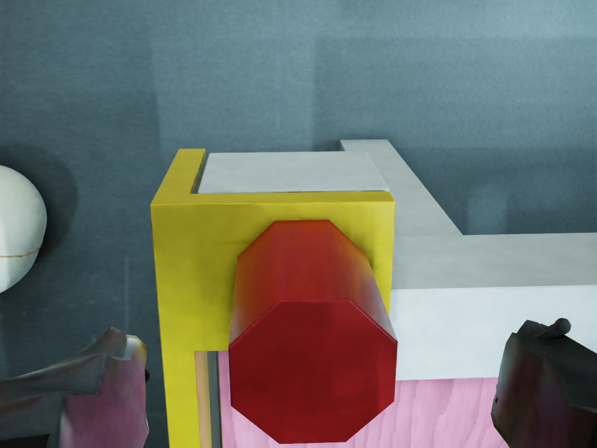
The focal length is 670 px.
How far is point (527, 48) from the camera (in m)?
0.24
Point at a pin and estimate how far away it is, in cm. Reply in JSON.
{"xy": [295, 329], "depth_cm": 8.5}
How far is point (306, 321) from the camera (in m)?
0.09
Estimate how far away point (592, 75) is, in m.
0.24
